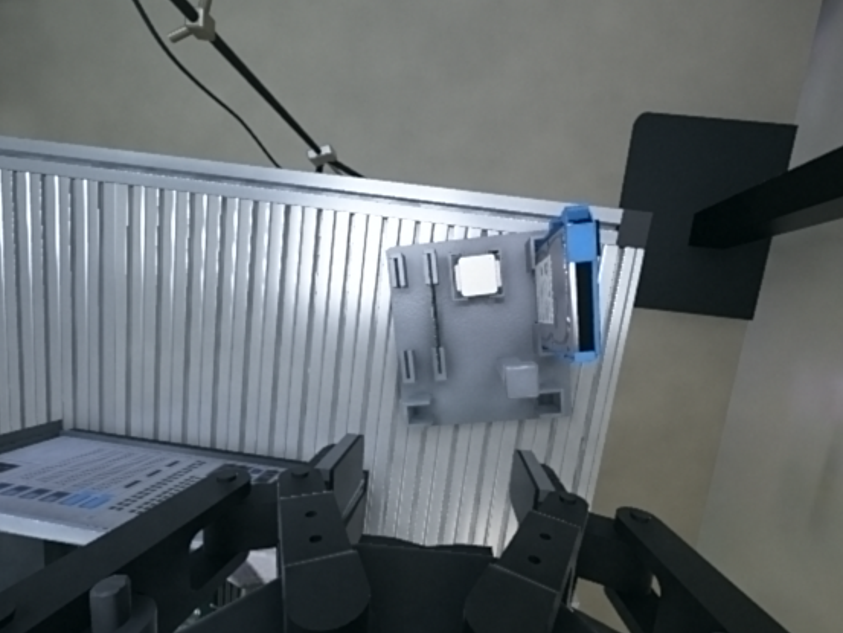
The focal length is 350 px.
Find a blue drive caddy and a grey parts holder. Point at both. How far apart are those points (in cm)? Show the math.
Blue drive caddy: pixel (558, 266), depth ≈ 29.1 cm
Grey parts holder: pixel (471, 377), depth ≈ 43.5 cm
Gap across the image ≈ 11.5 cm
Depth gap = 43.5 - 29.1 = 14.4 cm
Total distance = √(gap across the image² + depth gap²) = √(11.5² + 14.4²) = 18.4 cm
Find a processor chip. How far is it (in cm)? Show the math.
Position in the image: (471, 276)
Edges: (456, 277), (501, 273)
Apparent size = √((501 - 456)² + (277 - 273)²) = 45 px
Physical size ≈ 5.1 cm
Distance from the camera = focal length × physical size / apparent size = 350 × 5.1 / 45 = 39.7 cm
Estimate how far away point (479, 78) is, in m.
1.14
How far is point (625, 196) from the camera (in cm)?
114.1
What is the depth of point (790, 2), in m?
1.06
